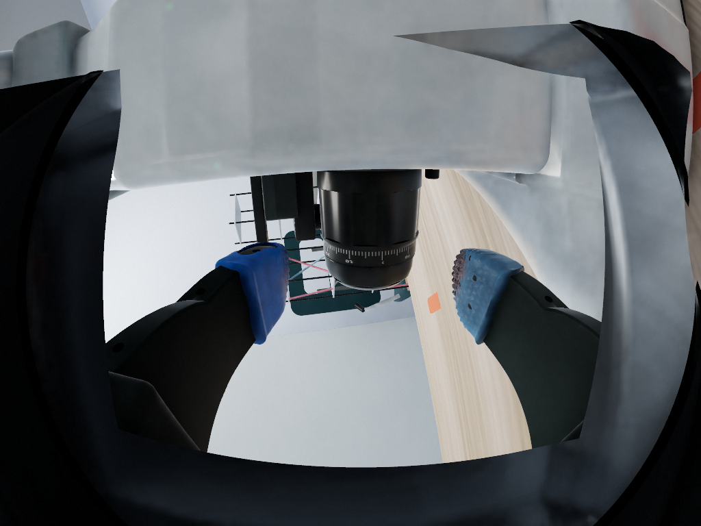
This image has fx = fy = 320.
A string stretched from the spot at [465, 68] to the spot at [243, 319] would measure 10.1 centimetres.
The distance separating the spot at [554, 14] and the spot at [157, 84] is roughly 12.8 centimetres.
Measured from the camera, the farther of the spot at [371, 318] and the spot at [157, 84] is the spot at [371, 318].
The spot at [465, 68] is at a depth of 7.8 centimetres.
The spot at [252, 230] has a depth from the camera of 181.6 centimetres.
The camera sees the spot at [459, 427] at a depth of 32.7 centimetres.
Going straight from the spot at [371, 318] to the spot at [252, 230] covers 86.0 centimetres.
